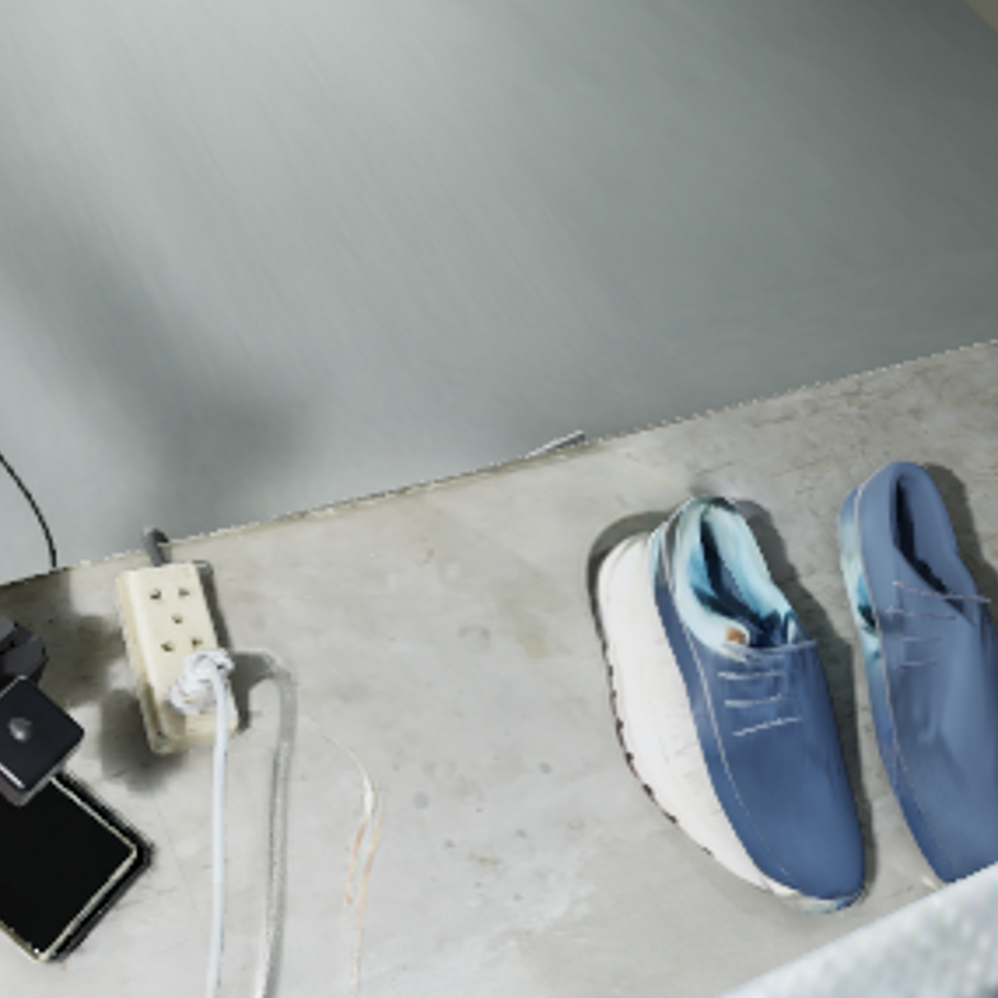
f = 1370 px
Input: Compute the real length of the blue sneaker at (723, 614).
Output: roughly 268 millimetres
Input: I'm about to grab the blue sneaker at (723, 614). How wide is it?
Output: roughly 89 millimetres
